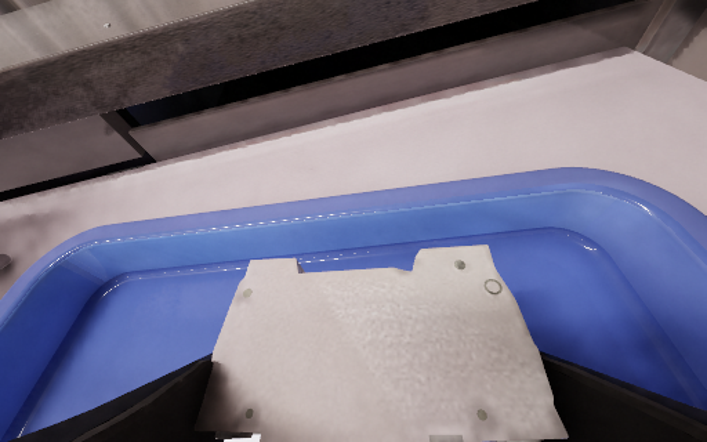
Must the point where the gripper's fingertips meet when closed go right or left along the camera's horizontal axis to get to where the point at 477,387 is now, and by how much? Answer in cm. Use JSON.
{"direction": "right", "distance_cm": 2.1}

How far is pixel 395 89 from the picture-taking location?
23.2 centimetres

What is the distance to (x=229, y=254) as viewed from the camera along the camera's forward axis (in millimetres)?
150

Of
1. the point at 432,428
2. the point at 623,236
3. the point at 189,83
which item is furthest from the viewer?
the point at 189,83

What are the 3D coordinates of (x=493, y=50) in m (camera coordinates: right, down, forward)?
(0.120, -0.146, 0.218)

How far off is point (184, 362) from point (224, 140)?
0.196 metres

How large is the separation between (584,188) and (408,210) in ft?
0.250

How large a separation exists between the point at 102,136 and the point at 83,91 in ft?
0.171

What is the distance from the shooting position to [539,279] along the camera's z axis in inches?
4.77

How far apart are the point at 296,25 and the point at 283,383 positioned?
0.201 metres

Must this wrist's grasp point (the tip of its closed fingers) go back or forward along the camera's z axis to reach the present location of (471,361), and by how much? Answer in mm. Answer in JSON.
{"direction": "back", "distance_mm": 21}

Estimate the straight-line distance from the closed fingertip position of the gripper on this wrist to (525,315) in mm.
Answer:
80

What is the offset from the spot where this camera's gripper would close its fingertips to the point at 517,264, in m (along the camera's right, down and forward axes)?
(0.077, -0.023, 0.050)

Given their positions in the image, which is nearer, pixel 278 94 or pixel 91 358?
pixel 91 358

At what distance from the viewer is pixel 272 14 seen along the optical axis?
163 mm

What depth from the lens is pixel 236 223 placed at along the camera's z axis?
0.449 feet

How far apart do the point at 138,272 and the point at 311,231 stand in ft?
0.398

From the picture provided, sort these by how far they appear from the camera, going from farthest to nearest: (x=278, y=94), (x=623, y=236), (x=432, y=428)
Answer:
(x=278, y=94) → (x=623, y=236) → (x=432, y=428)

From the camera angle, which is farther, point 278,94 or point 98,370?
point 278,94

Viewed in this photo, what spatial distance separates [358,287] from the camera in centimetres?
7.0

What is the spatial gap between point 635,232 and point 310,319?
0.136m

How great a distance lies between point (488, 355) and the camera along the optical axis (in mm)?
56

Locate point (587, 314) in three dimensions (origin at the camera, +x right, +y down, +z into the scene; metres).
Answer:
(0.100, 0.040, 0.109)

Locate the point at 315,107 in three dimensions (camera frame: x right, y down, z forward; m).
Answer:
(-0.035, -0.105, 0.235)

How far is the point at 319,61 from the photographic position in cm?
54.7

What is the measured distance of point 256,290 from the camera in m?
0.074

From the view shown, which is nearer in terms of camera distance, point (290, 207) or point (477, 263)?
point (477, 263)
